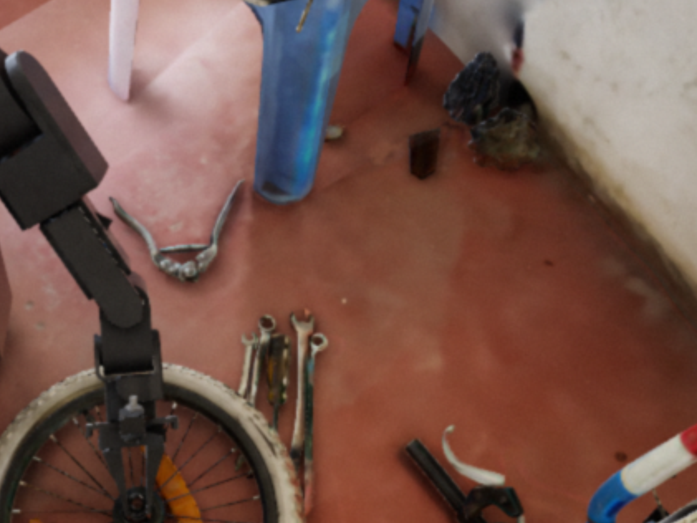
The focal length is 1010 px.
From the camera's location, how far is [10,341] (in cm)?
128.5

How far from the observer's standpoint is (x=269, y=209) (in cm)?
144.6

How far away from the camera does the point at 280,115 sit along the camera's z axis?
4.230ft

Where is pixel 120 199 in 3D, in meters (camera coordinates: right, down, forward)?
(-0.327, -0.088, 1.413)

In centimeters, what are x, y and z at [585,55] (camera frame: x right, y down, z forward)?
(32.1, -28.6, 141.8)

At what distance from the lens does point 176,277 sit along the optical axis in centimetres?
136.6

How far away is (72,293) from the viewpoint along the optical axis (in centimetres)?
133.1

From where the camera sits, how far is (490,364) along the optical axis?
1387mm

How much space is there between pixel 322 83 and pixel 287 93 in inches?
1.78

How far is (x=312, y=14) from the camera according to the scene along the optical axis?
44.62 inches

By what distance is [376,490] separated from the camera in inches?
50.38

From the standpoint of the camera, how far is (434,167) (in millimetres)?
1517

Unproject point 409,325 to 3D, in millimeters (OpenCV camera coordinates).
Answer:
(78, 82, 1395)
